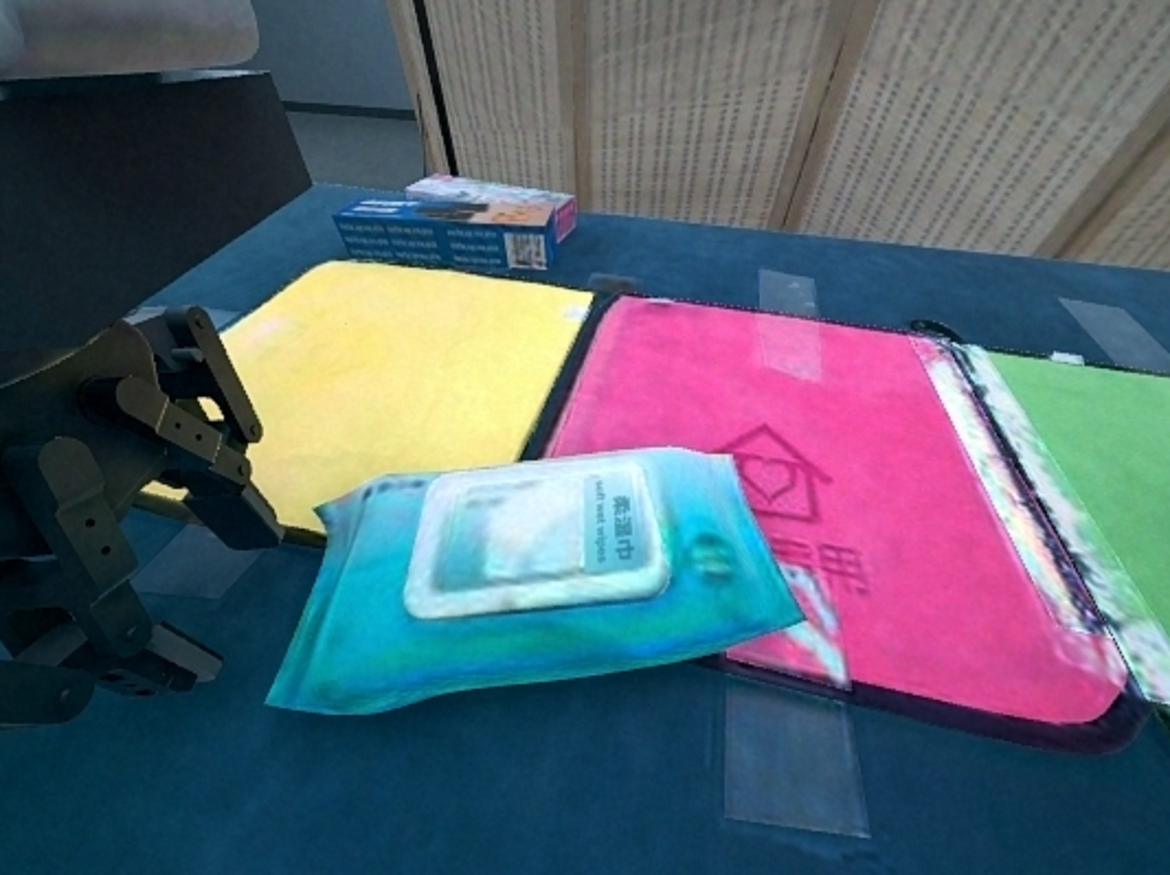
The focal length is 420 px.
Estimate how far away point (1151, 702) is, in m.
0.176
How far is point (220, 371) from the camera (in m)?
0.166
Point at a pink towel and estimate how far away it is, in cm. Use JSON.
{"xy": [841, 507], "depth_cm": 23.9}
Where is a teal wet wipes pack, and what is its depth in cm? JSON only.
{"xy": [453, 558], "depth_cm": 16.6}
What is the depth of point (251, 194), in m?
0.094
